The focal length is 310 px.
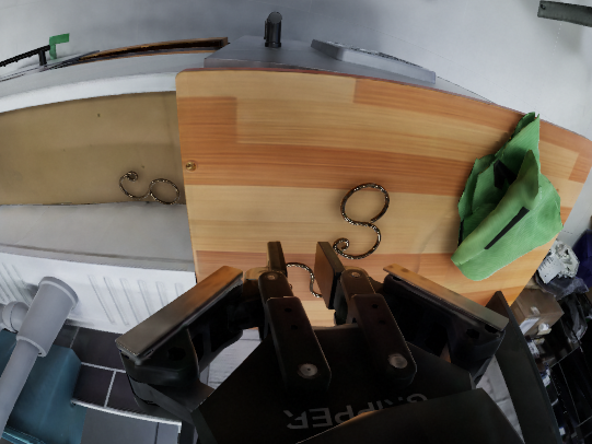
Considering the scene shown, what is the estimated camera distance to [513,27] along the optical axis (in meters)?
0.608

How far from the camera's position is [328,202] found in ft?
0.704

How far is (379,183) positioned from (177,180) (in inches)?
8.10

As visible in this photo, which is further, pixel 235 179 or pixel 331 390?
pixel 235 179

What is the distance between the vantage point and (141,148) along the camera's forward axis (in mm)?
270

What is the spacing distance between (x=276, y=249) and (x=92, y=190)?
0.877 ft

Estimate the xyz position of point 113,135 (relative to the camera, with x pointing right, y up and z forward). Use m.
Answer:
(-0.178, 0.087, 0.253)

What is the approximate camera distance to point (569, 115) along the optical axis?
2.549ft

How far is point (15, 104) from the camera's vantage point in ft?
0.480

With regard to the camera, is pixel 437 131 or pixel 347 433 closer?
pixel 347 433

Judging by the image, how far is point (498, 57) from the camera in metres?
0.665

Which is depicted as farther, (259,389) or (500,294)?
(500,294)

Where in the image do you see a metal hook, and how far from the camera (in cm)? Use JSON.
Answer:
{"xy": [369, 225], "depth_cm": 22.5}

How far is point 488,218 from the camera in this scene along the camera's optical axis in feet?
0.658

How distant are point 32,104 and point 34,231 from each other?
6.98 inches

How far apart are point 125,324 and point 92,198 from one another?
15.4 cm

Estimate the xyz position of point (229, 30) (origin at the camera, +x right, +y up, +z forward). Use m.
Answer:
(-0.140, 0.444, 0.595)

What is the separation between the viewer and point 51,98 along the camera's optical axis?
0.152 metres

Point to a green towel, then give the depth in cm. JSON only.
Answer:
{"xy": [506, 198], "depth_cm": 18.6}
